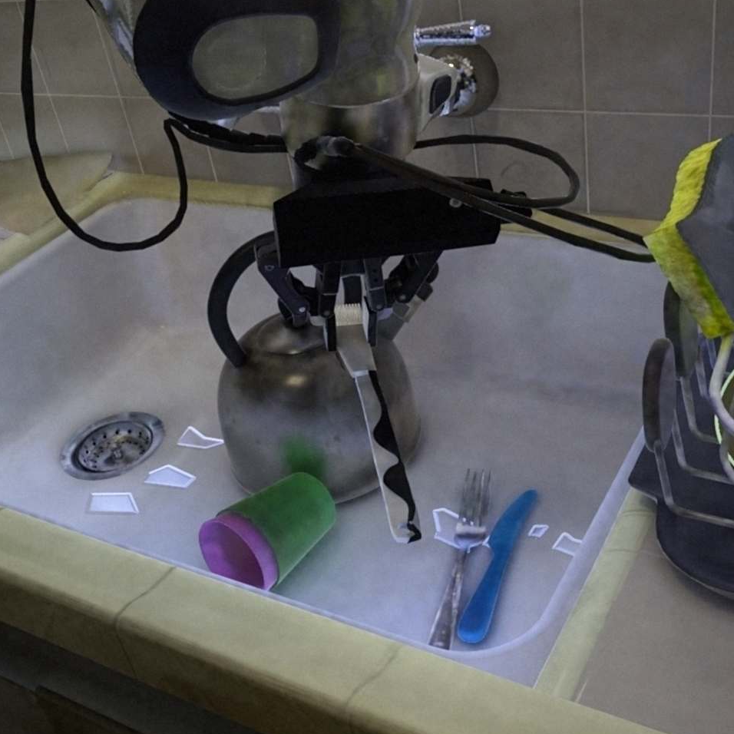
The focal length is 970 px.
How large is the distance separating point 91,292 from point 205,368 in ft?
0.533

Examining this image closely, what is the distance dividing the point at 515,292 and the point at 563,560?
28.2 centimetres

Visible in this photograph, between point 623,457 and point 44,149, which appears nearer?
point 623,457

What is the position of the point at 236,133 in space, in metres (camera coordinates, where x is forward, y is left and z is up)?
(0.642, 0.086, 0.153)

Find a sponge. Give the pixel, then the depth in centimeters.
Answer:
(715, 215), 50.1 centimeters

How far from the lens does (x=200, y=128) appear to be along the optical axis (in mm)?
652

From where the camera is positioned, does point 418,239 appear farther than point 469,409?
No

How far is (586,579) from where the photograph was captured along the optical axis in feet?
1.824

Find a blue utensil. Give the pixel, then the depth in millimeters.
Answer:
(467,630), 727 millimeters

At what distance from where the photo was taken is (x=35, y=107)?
120.1cm

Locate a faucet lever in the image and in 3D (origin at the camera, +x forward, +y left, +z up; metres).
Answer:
[468,33], at (0.764, -0.080, 0.261)

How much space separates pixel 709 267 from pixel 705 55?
369 mm

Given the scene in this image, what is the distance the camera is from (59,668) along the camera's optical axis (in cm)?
67.7

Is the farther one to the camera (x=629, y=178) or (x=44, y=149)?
(x=44, y=149)

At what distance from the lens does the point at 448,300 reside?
99.4 cm

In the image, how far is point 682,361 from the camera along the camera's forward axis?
50.9 centimetres

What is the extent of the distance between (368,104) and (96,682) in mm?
419

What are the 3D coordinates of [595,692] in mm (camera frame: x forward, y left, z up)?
(477, -112, -160)

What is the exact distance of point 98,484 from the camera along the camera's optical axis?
0.983 metres

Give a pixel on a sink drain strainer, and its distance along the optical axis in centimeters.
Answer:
[103,448], 106.4 centimeters

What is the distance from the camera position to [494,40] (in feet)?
2.802
